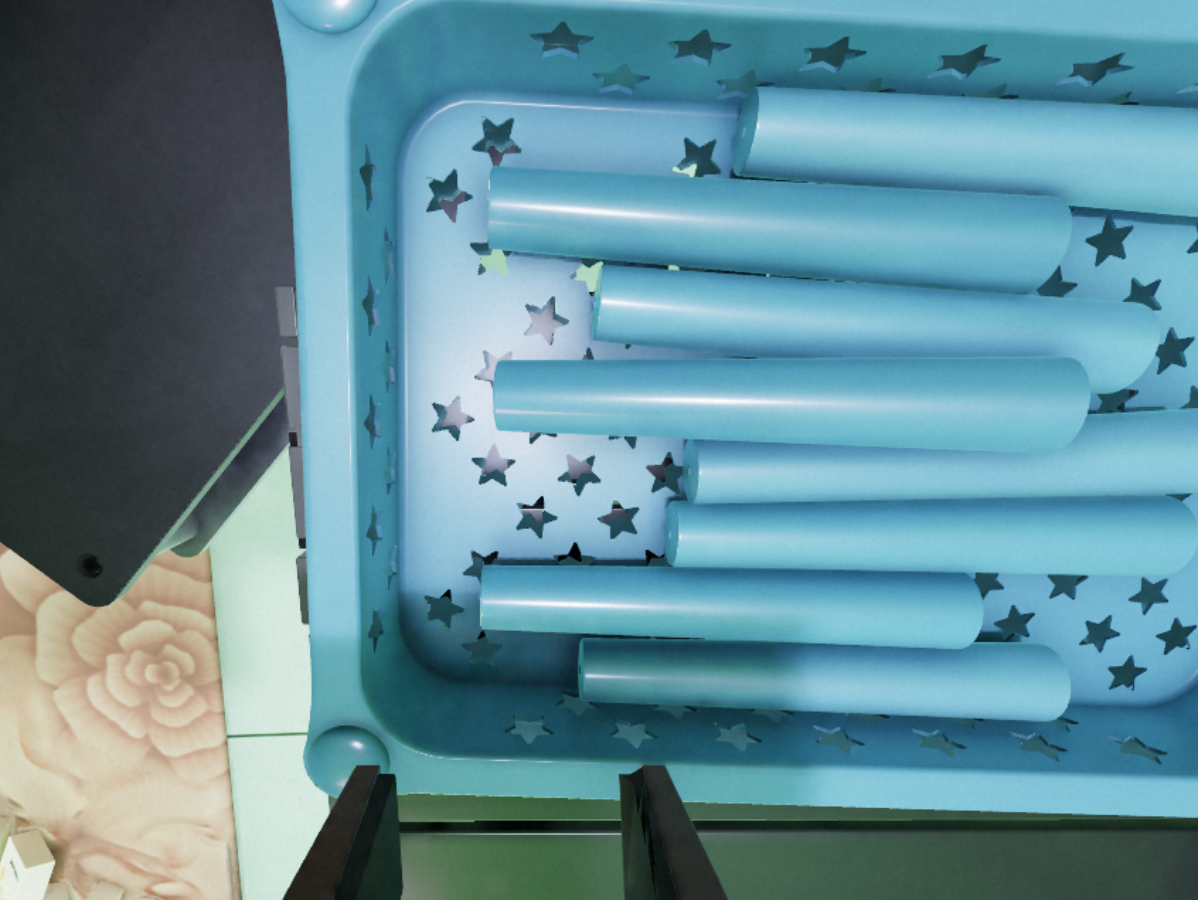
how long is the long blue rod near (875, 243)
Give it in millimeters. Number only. 130
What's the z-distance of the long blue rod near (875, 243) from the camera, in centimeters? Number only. 14
